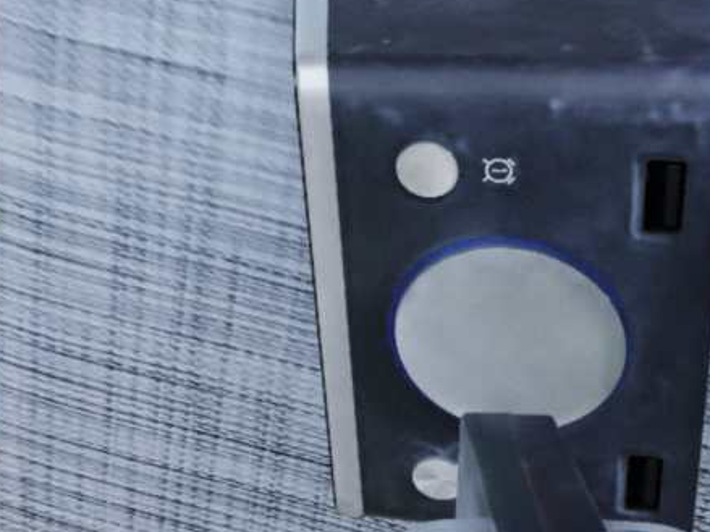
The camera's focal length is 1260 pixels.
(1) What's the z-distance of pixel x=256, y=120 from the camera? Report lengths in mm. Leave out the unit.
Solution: 281
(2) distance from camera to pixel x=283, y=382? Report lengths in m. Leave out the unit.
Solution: 0.32
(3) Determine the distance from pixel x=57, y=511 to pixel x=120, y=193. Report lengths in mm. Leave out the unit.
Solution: 112
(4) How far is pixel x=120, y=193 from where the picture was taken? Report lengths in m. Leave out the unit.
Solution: 0.30
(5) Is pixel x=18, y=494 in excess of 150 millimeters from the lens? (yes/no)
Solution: Yes
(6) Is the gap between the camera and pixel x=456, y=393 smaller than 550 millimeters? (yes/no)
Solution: Yes
